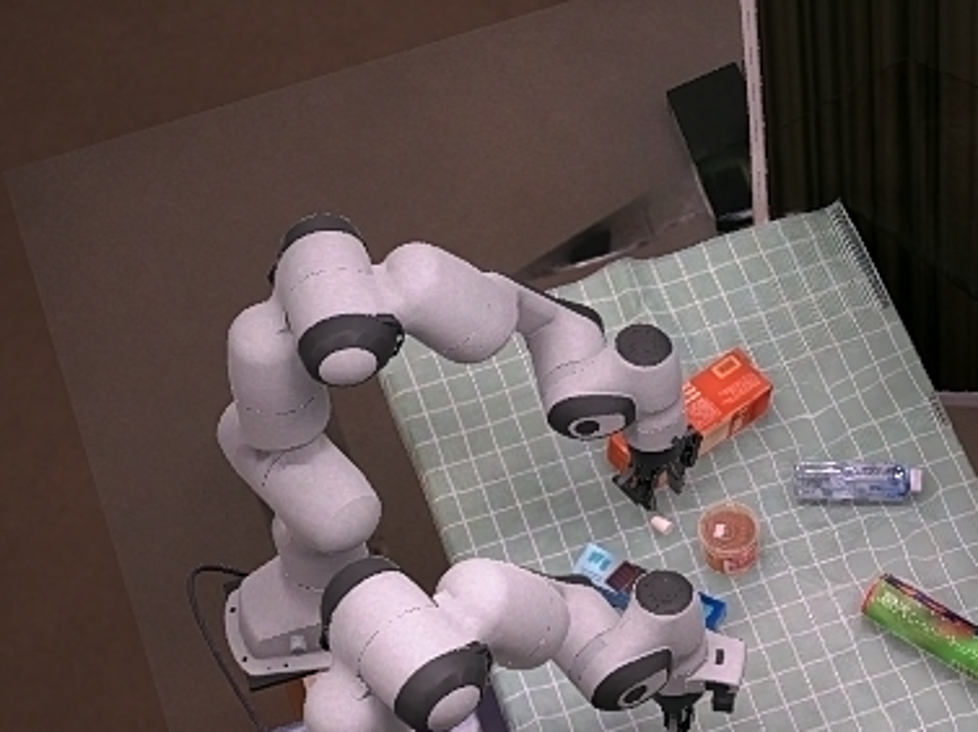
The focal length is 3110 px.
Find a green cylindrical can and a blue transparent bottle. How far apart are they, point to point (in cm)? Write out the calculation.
Green cylindrical can: pixel (942, 624), depth ≈ 403.1 cm
Blue transparent bottle: pixel (818, 481), depth ≈ 417.8 cm
Difference in the image plane ≈ 24.6 cm
Depth difference = 417.8 − 403.1 = 14.7 cm
Total distance = √(difference in the image plane² + depth difference²) = √(24.6² + 14.7²) = 28.7 cm
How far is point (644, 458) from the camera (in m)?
3.98
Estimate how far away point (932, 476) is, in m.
4.23
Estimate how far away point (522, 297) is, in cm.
380.9
